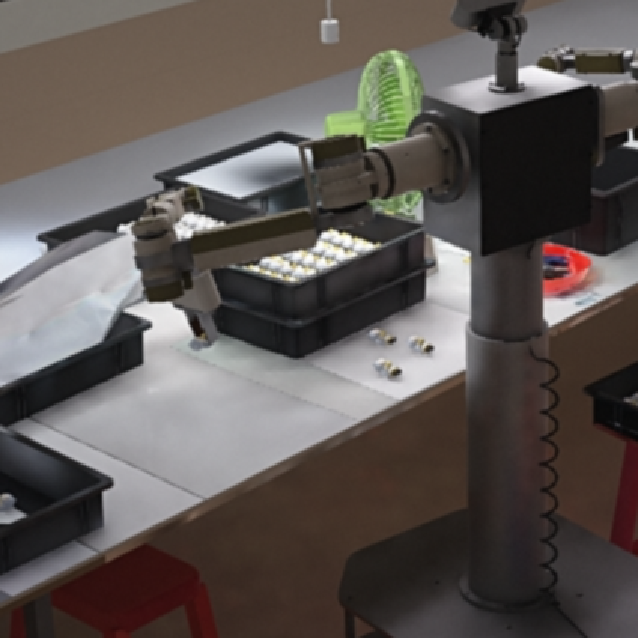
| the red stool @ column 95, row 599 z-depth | 3.91 meters |
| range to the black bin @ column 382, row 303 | 4.31 meters |
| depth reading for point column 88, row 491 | 3.46 meters |
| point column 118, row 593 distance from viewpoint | 3.93 meters |
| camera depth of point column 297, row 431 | 3.85 meters |
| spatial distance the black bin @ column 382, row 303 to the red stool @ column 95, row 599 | 0.90 meters |
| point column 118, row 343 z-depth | 4.08 meters |
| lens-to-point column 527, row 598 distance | 3.97 meters |
